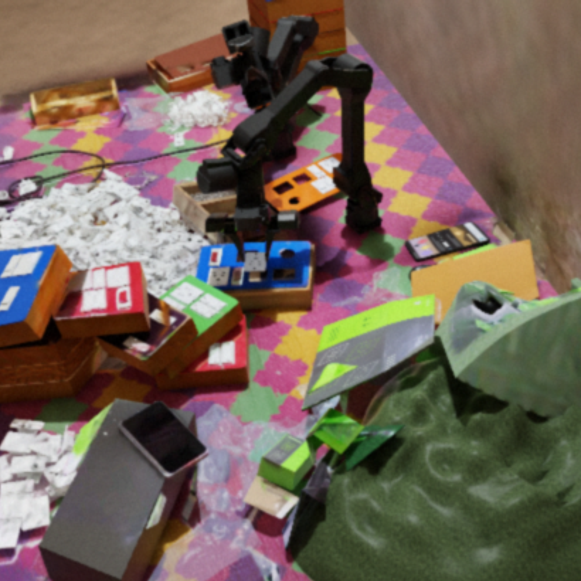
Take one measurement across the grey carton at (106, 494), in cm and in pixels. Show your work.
Real span: about 16.1 cm
Edges: (73, 480), (167, 519)
Apparent span = sqrt((167 - 73)^2 + (519 - 480)^2) = 102 px
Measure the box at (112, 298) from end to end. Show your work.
Real span: about 16.3 cm
Edges: (56, 303), (147, 295)
Apparent span = sqrt((147 - 56)^2 + (303 - 295)^2) = 91 px
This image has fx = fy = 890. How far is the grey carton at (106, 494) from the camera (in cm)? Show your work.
Depth = focal length * real span / apparent span = 890 * 16.1 / 102 = 140.5 cm
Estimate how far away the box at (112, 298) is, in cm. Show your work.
Depth = focal length * real span / apparent span = 890 * 16.3 / 91 = 159.4 cm
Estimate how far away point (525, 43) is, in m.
1.670
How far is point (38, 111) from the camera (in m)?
2.468
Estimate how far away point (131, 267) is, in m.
1.678
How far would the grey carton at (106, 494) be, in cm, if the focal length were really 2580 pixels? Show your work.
Depth = focal length * real span / apparent span = 2580 * 16.1 / 102 = 407.2 cm
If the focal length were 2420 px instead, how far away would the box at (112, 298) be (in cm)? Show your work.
Depth = focal length * real span / apparent span = 2420 * 16.3 / 91 = 433.5 cm
